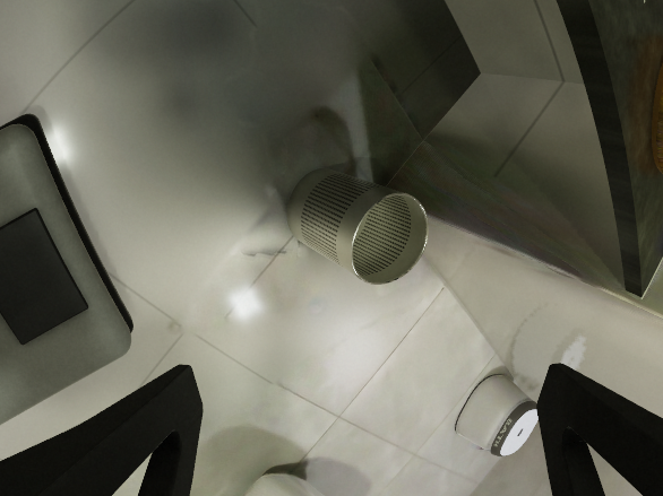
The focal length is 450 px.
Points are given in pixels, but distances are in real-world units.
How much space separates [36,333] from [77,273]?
0.438ft

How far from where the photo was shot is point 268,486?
1292 millimetres

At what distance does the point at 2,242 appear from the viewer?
0.579 metres

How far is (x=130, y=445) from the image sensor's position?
62 mm

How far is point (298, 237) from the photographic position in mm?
1084

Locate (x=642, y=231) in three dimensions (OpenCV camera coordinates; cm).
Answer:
(43.9, -2.9, 52.5)

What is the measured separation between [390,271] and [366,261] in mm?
83

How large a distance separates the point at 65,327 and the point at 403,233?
0.734 meters

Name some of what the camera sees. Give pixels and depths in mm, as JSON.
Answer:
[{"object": "perforated waste bin", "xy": [387, 240], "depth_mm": 1045}]

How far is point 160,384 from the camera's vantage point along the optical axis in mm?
78

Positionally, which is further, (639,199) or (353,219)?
(353,219)

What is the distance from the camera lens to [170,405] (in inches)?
3.08

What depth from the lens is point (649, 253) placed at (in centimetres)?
57.9

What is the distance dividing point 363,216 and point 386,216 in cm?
23.2

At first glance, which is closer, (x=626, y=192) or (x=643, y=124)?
(x=643, y=124)

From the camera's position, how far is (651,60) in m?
0.405

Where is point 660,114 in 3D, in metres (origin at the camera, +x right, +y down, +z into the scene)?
(0.400, -0.171, 0.426)

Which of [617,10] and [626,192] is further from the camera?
[626,192]
